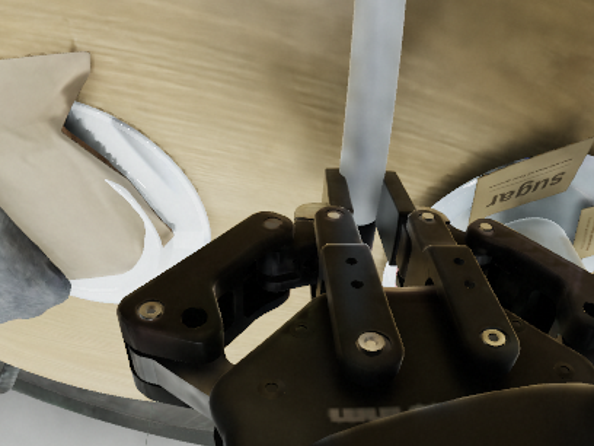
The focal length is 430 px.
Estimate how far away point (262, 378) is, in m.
0.074
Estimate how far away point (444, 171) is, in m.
0.225
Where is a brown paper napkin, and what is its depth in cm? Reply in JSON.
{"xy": [74, 220], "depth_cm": 23.7}
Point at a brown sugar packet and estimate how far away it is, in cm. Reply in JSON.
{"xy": [498, 184], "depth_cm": 21.3}
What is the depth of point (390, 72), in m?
0.131
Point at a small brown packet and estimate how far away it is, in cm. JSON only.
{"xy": [590, 236], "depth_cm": 24.5}
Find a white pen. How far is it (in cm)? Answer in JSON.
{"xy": [377, 32], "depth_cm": 12.3}
